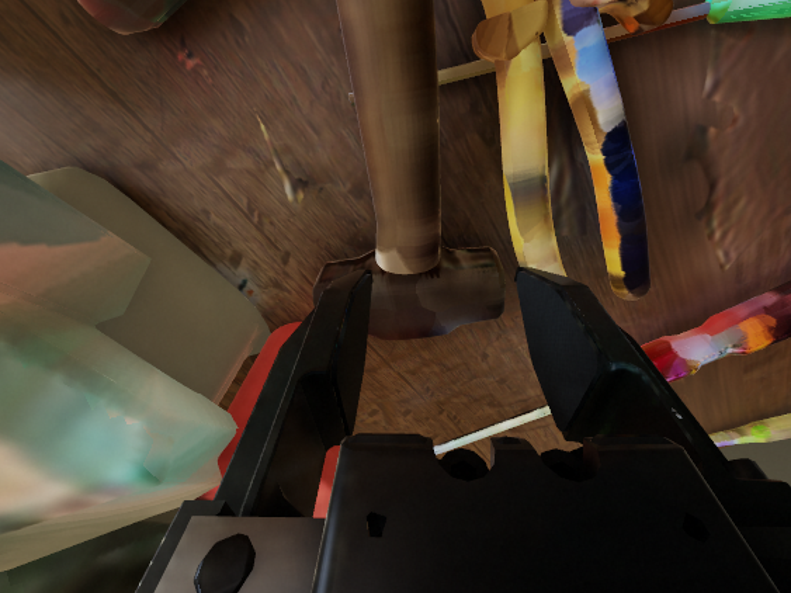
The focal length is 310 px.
[INFO] the yellow screwdriver at <783, 430> left-right relation to gripper: Right
[INFO] left or right from the jaws to the yellow blue pliers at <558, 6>: Right
[INFO] the multicolored screwdriver at <722, 329> distance to camera: 17.0cm
[INFO] the brown sledge hammer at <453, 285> forward separation from the jaw tips along the gripper's axis: 1.7cm
[INFO] the yellow screwdriver at <783, 430> camera distance: 23.6cm
